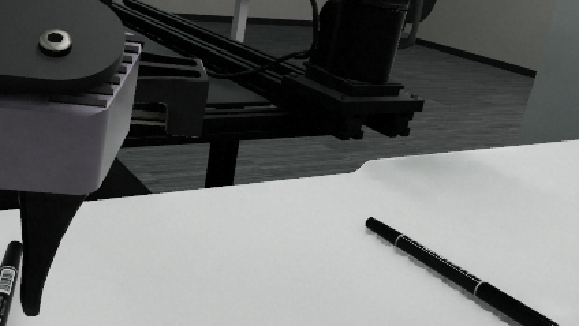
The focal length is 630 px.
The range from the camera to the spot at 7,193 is 87.4cm.
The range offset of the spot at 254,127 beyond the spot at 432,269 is 33.1cm.
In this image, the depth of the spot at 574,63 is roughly 97.4cm.
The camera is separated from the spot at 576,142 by 80.0cm.
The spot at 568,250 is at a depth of 48.6cm.
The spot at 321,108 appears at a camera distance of 71.8cm.
